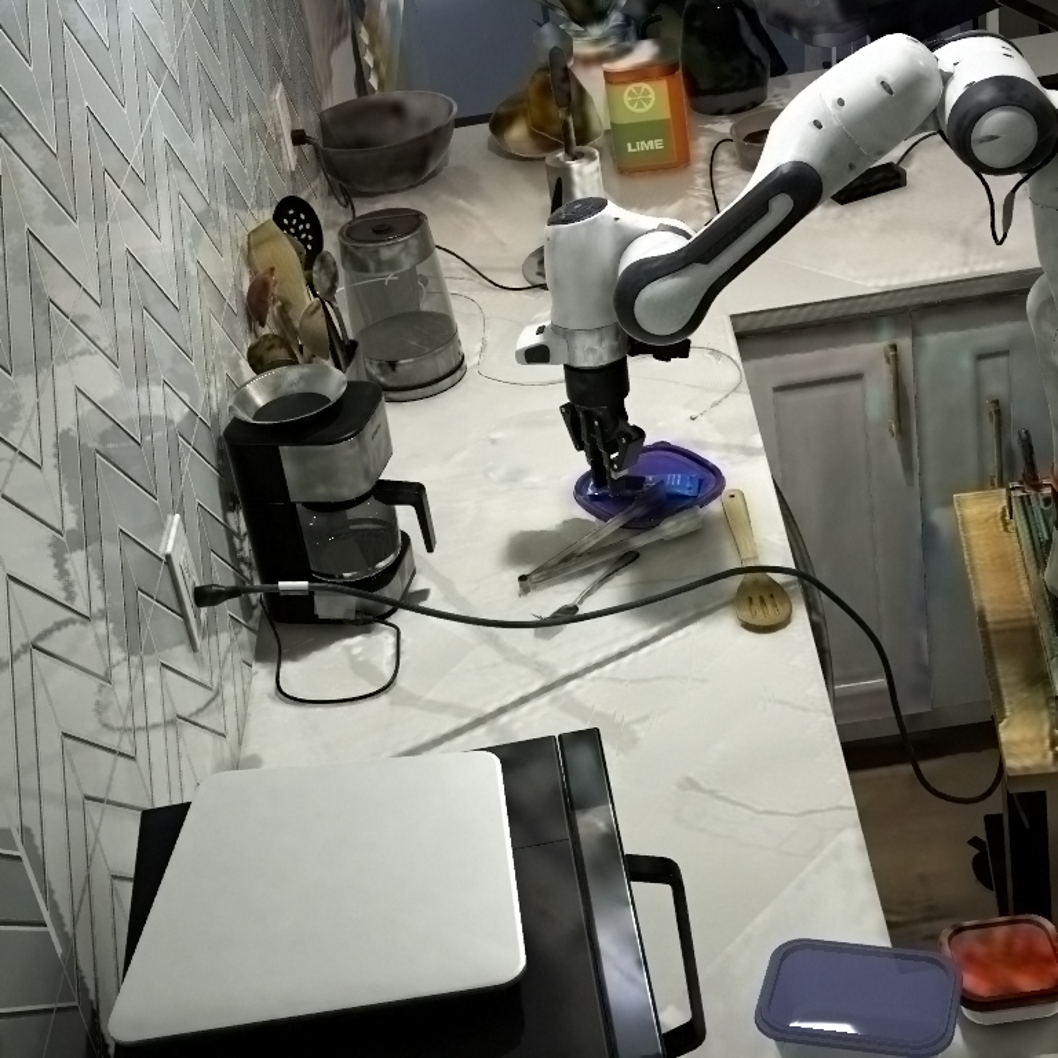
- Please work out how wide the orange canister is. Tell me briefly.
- Approximately 0.13m.
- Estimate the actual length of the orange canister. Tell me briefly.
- Roughly 0.22m.
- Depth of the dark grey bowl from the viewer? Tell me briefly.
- Depth: 3.59m.
